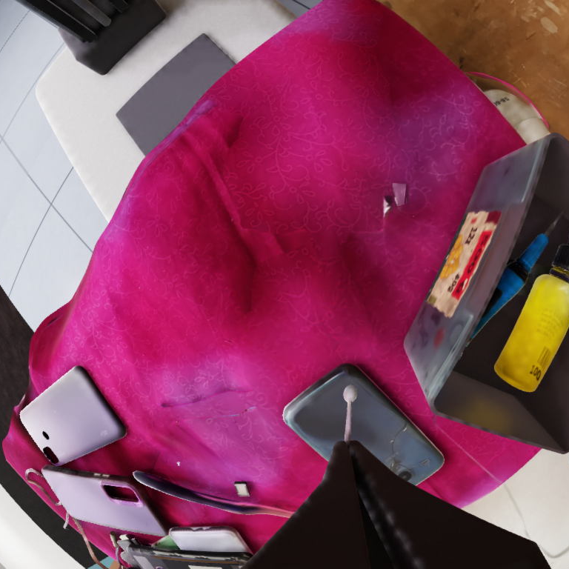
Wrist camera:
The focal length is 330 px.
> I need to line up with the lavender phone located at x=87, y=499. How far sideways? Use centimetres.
Left: 25.9 cm
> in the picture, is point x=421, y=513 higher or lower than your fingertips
Lower
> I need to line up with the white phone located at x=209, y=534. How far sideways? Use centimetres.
Left: 10.8 cm
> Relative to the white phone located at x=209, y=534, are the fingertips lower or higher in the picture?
Higher
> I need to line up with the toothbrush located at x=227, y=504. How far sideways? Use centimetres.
Left: 8.2 cm
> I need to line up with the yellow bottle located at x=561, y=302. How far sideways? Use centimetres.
Right: 13.6 cm
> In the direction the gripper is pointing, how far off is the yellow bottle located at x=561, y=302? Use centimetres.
6.1 cm
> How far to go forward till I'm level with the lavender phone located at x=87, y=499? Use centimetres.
10.7 cm
